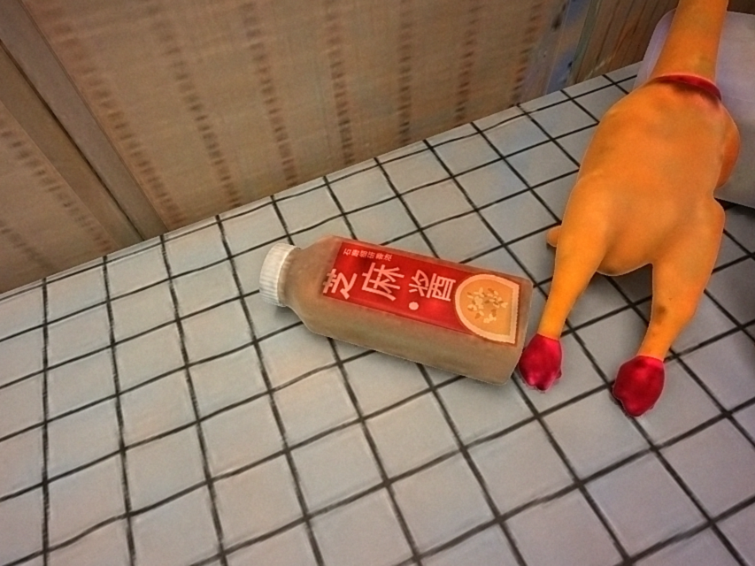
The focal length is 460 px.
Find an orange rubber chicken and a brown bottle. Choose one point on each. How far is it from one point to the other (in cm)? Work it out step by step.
Orange rubber chicken: pixel (666, 159), depth ≈ 24.1 cm
Brown bottle: pixel (366, 289), depth ≈ 26.0 cm
Offset in the image plane ≈ 17.2 cm
Depth offset = 26.0 − 24.1 = 1.9 cm
Straight-line distance = √(offset in the image plane² + depth offset²) = √(17.2² + 1.9²) = 17.3 cm
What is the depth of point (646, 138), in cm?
24.6
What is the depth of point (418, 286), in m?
0.258
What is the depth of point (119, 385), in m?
0.302
